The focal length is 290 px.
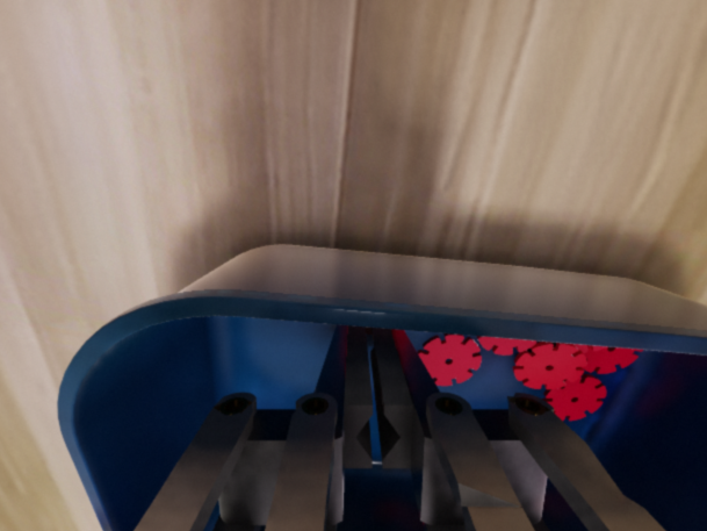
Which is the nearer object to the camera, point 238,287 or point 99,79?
point 238,287

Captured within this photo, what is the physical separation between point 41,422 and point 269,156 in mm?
209

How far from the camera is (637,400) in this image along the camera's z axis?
0.152 m

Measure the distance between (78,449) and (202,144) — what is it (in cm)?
10.2

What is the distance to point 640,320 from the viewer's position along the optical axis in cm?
7.9

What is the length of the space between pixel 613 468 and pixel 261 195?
23.3cm

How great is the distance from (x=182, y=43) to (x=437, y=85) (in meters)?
0.088

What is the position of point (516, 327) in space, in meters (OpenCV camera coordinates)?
(0.036, 0.013, 0.064)

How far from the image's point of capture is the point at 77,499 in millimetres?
202

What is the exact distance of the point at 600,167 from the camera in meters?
0.116

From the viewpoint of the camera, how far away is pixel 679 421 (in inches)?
5.33

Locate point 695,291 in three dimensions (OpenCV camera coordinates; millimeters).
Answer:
(162, 12, 138)

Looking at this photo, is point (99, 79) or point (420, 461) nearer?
point (420, 461)

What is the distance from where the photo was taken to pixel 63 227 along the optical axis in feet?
0.409

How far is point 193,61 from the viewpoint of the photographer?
10.1cm

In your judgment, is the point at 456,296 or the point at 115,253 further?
the point at 115,253

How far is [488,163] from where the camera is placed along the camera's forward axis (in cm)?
11.5

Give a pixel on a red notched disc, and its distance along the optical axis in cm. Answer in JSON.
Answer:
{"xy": [560, 356], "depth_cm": 14.1}
